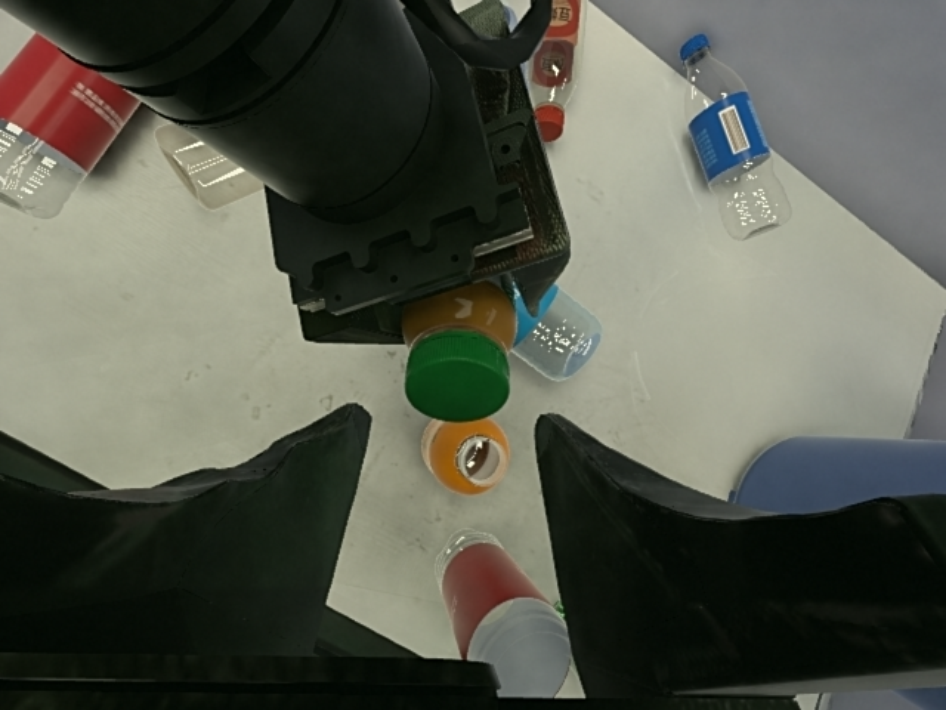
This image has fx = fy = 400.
- What's the remaining forward stroke to the orange plastic bottle seen at column 478, row 460, in millimeters?
- 100 mm
- Give the horizontal offset in the image from the fingertips to the point at column 408, row 37. Report lengths in millimeters.
- Left by 9 mm
- Is the orange plastic bottle seen at column 478, row 460 further left than the gripper is? Answer yes or no.
- No
- How far forward until the jaws are level with the point at column 238, row 447, in millimeters?
- 87 mm
- what sideways move puts the gripper in line with the point at column 689, row 463, in millimeters?
- Right by 243 mm
